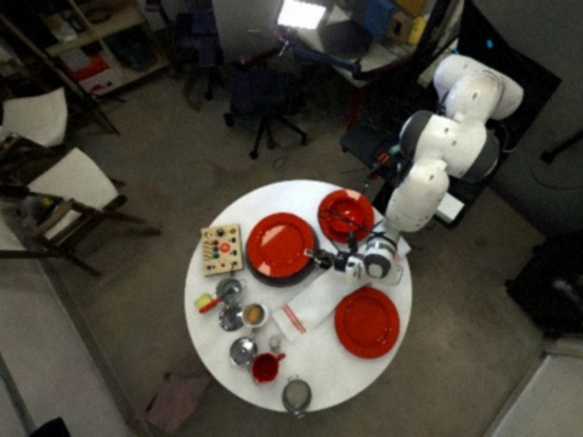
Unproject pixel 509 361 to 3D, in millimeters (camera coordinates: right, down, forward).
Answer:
(1434, 935, 1521)

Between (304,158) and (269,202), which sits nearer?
(269,202)

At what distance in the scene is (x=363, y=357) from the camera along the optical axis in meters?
0.929

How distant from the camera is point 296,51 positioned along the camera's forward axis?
99.4 cm

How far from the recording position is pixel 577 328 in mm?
1262

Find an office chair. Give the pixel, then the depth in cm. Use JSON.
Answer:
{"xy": [253, 88], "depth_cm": 184.2}

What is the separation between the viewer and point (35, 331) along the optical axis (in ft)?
4.797

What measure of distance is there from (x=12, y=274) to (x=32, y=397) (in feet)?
2.347

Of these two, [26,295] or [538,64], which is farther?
[26,295]

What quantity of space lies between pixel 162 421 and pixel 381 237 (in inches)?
51.57

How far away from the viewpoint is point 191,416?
5.116 feet

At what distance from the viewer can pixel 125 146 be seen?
222.9 cm

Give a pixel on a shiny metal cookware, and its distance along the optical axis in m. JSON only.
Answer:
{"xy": [243, 352], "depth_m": 0.947}

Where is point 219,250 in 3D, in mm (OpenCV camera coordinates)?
(-275, 129, 1100)

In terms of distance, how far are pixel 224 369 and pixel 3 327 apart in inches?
42.74

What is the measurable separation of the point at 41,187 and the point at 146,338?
1042mm

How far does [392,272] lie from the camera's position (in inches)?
31.46

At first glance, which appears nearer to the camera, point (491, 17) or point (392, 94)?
point (392, 94)

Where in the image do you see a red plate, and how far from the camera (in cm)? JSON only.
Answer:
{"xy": [289, 240], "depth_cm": 103.8}

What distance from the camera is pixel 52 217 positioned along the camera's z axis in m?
1.372
